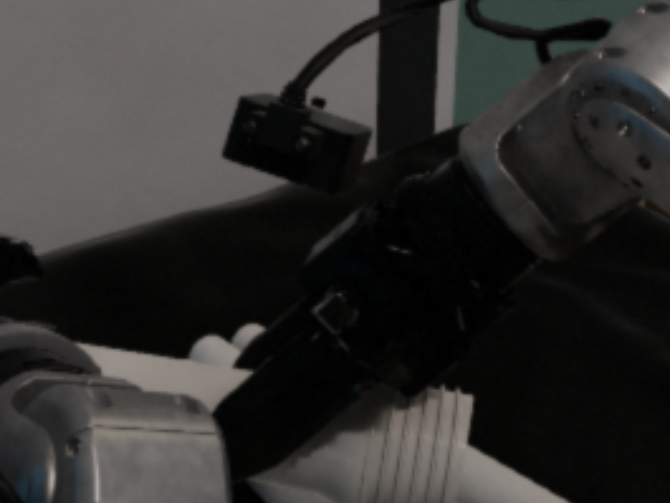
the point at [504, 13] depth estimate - 131.4 centimeters
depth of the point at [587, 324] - 91.8 centimeters
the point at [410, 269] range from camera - 44.3 centimeters
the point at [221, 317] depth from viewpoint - 92.6 centimeters
